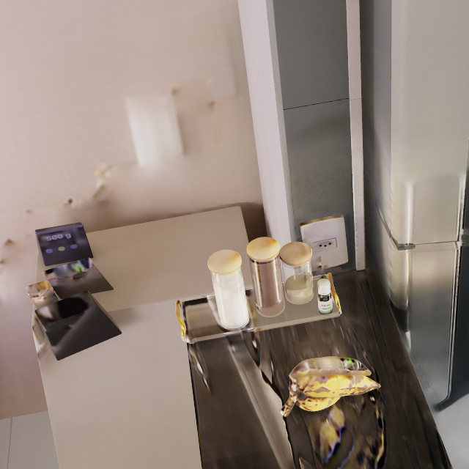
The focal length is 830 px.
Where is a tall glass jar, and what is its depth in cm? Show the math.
Position in the image: (267, 293)
Endpoints: (252, 287), (282, 284)
Size in the image = √((282 - 252)² + (287 - 284)²) = 30 px
Physical size ≈ 5.6 cm
Distance = focal length · physical size / size in the image = 830 · 5.6 / 30 = 154.9 cm
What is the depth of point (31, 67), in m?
2.021
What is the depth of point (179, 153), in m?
2.242
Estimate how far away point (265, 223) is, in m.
2.442
